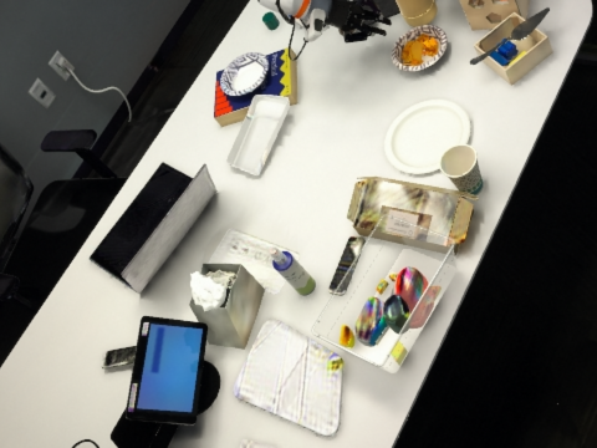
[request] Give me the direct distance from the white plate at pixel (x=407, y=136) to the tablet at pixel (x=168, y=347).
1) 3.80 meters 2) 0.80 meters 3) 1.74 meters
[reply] 2)
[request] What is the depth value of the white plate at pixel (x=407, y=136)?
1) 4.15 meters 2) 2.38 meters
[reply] 2)
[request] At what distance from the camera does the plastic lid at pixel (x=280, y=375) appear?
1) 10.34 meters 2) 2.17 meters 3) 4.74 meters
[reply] 2)
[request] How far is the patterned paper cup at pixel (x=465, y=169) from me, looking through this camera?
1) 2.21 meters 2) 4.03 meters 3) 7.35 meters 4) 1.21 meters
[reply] 1)
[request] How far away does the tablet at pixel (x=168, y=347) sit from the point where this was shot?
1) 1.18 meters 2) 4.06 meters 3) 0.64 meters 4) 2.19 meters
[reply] 4)
